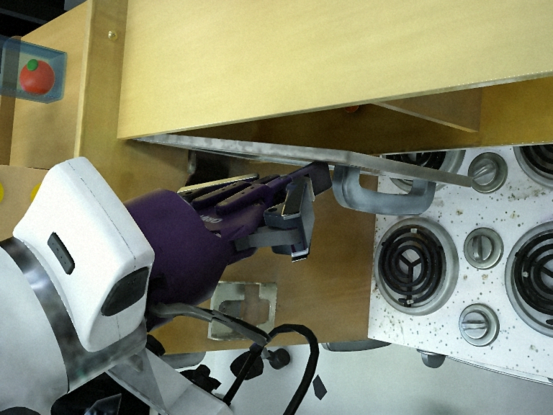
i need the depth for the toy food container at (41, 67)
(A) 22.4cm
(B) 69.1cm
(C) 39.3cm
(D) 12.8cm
(B) 69.1cm
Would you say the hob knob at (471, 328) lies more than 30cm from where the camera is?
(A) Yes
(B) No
(A) Yes
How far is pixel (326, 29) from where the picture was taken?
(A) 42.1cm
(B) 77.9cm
(A) 42.1cm
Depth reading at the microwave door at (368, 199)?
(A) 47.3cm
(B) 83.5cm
(A) 47.3cm
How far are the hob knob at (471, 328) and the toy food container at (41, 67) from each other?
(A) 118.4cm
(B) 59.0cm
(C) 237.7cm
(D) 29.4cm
(B) 59.0cm
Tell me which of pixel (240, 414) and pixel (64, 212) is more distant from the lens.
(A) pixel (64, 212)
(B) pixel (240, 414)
(B) pixel (240, 414)
